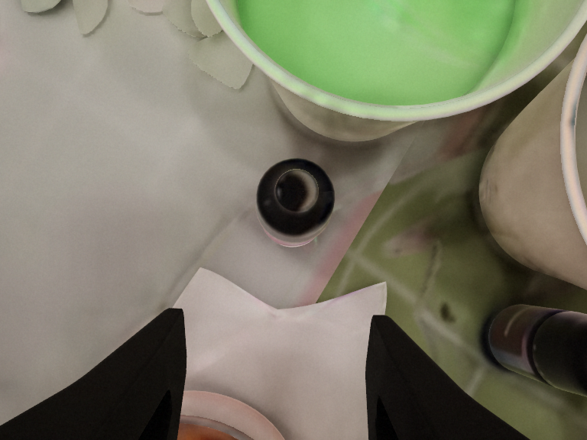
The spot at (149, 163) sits 20.3 centimetres from the camera.
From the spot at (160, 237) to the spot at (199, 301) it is 2.5 centimetres.
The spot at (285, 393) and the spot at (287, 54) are 10.4 centimetres apart.
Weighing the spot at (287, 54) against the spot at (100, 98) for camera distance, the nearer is the spot at (287, 54).
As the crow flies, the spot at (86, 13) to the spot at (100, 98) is 2.8 centimetres.
